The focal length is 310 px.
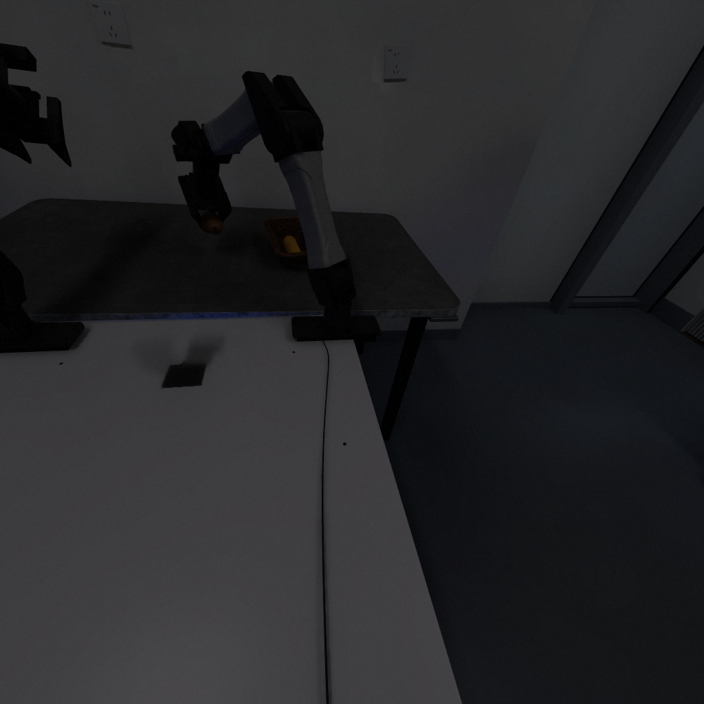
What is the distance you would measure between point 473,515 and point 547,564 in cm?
27.0

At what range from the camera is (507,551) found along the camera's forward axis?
3.659 ft

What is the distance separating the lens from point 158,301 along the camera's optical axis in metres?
0.758

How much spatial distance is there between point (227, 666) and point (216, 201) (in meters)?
0.902

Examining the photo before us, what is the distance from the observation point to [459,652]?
2.960 ft

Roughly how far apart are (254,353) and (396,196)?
1.085m

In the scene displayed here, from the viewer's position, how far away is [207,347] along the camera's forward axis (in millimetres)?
648

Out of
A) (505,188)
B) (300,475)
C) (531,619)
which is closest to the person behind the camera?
(300,475)

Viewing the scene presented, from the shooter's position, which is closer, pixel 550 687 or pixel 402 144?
pixel 550 687

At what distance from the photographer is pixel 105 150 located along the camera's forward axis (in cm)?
110.8

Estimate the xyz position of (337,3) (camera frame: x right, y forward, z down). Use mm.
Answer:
(-44, 974, -1078)

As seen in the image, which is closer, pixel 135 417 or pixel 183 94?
pixel 135 417

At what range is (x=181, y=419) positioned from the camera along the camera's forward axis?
509 mm

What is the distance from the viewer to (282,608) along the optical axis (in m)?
0.339

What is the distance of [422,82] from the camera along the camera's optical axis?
3.735ft

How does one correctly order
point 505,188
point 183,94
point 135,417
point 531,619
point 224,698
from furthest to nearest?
point 505,188 > point 183,94 > point 531,619 > point 135,417 > point 224,698

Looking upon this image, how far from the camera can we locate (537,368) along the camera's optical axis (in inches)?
74.79

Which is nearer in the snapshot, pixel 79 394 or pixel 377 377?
pixel 79 394

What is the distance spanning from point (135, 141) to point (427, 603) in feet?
5.004

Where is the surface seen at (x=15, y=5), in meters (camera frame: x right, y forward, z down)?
(-0.929, 0.868, -0.955)

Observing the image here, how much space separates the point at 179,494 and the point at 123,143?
1.282 meters

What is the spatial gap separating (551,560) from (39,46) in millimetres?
2306

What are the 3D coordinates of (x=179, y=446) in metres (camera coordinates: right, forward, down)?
(-0.259, 0.472, 0.142)
